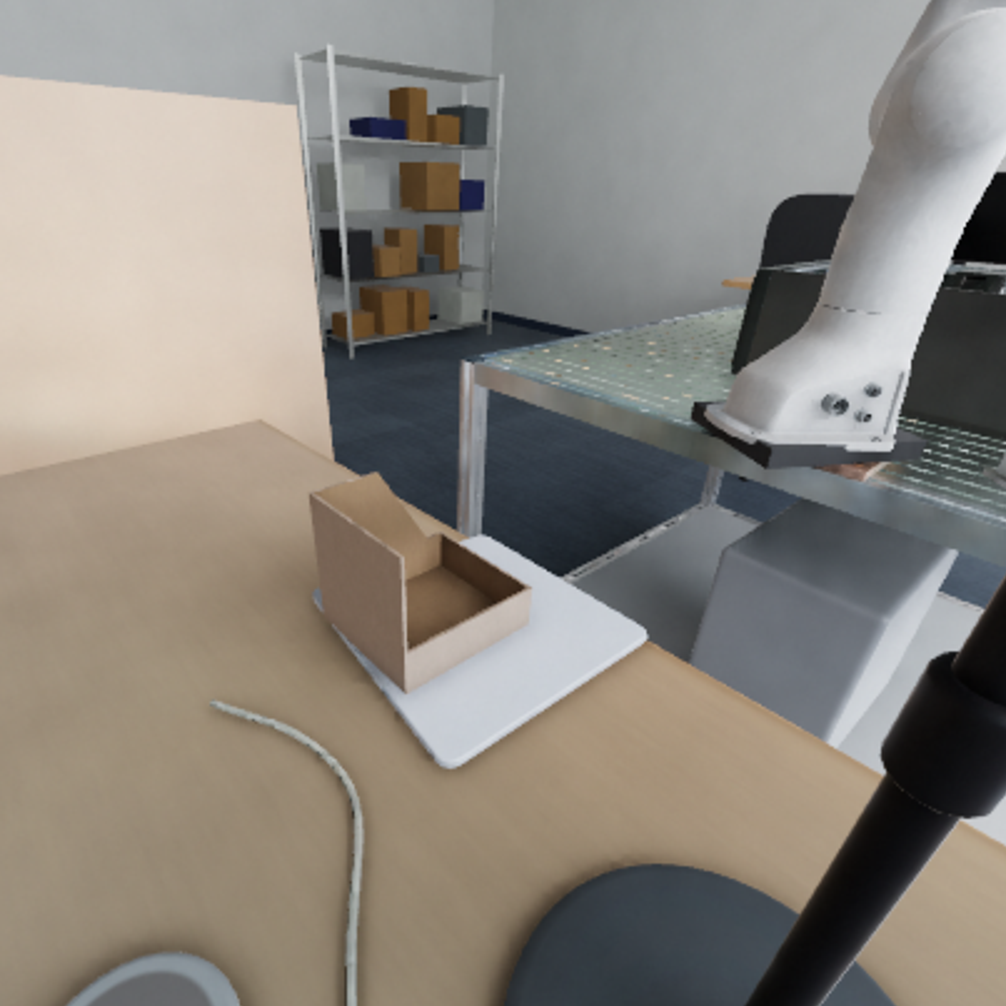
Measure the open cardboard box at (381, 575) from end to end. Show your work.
Actual span ≈ 18.2 cm
Edge pixels: (312, 524), (483, 651)
Span in pixels = √((483 - 312)² + (651 - 524)²) = 213 px
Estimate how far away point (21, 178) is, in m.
0.725
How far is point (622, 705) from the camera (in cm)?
48.1
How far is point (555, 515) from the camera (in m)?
2.358
